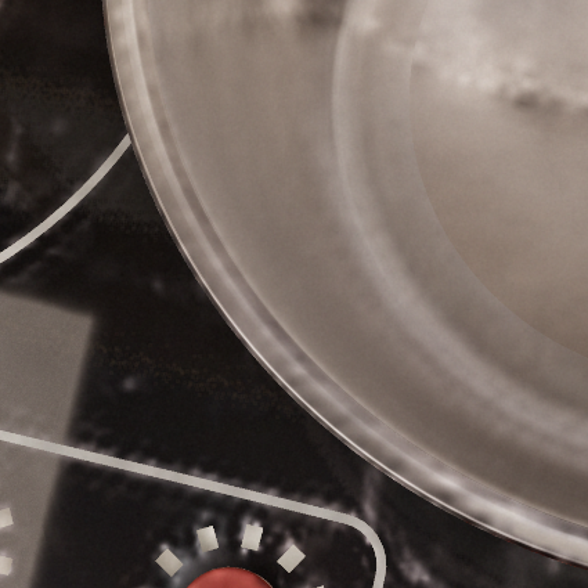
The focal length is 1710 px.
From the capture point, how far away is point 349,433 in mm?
143

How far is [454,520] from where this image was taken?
189 millimetres

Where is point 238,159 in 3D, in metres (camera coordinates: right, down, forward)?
(-0.006, -0.014, 0.180)

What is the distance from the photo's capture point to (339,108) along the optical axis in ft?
0.653

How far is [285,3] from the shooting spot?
0.640 ft

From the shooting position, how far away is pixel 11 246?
201mm

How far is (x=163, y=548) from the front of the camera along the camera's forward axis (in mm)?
192

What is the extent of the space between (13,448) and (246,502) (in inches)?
1.08

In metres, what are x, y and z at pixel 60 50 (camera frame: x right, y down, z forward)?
(-0.028, -0.029, 0.206)

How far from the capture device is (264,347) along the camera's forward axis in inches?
5.73

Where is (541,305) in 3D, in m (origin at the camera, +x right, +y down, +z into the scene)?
(0.028, 0.001, 0.192)

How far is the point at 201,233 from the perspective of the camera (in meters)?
0.148

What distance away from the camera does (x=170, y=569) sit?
0.191m
